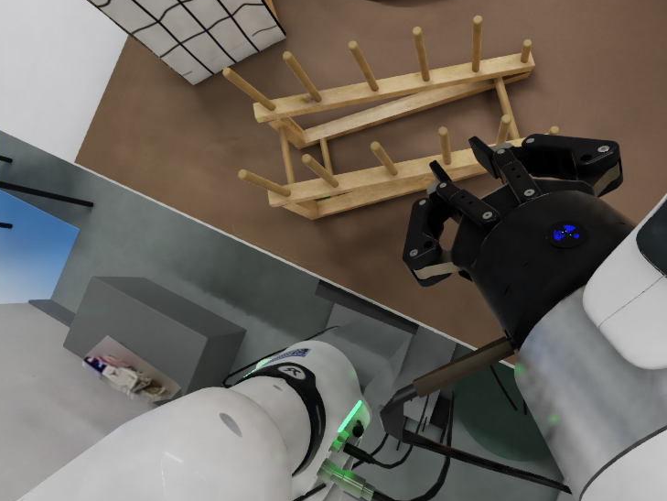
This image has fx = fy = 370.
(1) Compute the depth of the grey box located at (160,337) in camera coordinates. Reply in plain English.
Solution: In this image, the depth of the grey box located at (160,337) is roughly 120.4 cm.
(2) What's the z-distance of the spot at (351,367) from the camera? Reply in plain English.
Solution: The camera's distance to the spot at (351,367) comes out to 53.4 cm.
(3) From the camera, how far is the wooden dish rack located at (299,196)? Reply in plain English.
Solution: In this image, the depth of the wooden dish rack located at (299,196) is roughly 37.9 cm.
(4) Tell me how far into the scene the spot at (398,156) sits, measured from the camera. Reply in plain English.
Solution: Along the camera's viewing axis, the spot at (398,156) is 43.8 cm out.
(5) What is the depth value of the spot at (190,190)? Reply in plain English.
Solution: Relative to the camera, the spot at (190,190) sits at a depth of 53.6 cm.
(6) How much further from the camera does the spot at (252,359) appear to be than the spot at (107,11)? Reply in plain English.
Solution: The spot at (252,359) is farther from the camera than the spot at (107,11) by 90.1 cm.
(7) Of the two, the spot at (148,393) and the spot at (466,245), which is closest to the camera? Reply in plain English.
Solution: For the spot at (148,393) versus the spot at (466,245), closer to the camera is the spot at (466,245).
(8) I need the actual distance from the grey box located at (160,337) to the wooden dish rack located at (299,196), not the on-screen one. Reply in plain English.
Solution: In the real scene, the grey box located at (160,337) and the wooden dish rack located at (299,196) are separated by 100.9 cm, point to point.
